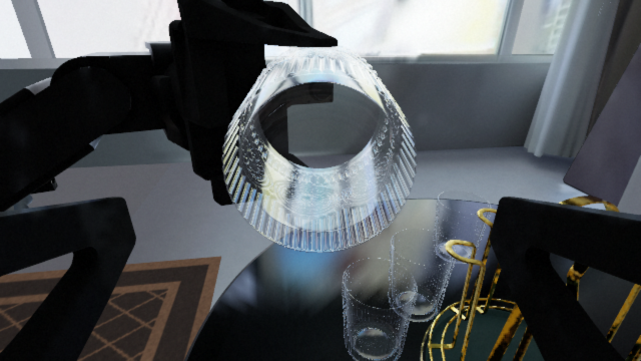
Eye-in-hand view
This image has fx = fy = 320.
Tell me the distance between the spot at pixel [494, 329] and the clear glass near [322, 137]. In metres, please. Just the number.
0.413
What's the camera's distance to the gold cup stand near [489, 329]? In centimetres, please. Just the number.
39.5
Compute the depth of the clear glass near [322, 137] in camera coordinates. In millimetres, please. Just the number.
104
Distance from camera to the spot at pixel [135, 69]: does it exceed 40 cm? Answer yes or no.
No
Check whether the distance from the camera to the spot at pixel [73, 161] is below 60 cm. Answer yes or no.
Yes
